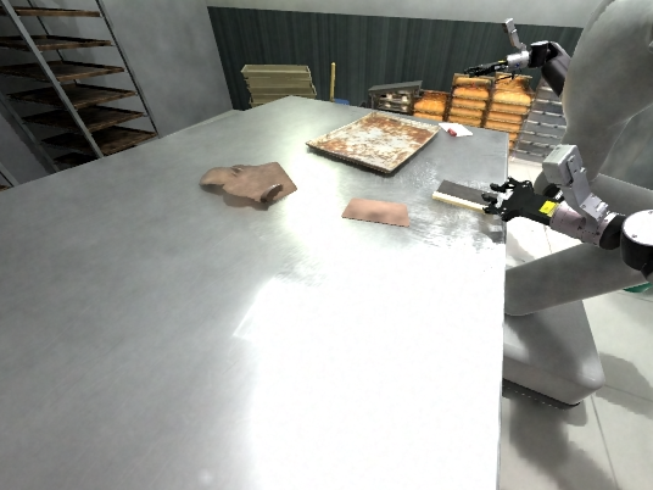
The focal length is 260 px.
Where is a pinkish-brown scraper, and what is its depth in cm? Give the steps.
Location: (383, 210)
Edges: (346, 207), (408, 215)
Apparent size = √((408 - 346)² + (215 - 207)²) = 63 px
Physical size ≈ 14.5 cm
Depth = focal length · physical size / apparent size = 260 · 14.5 / 63 = 59.8 cm
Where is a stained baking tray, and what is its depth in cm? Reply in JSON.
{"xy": [388, 148], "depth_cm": 90.6}
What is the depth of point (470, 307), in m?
0.421
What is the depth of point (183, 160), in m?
0.775
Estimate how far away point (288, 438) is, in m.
0.283
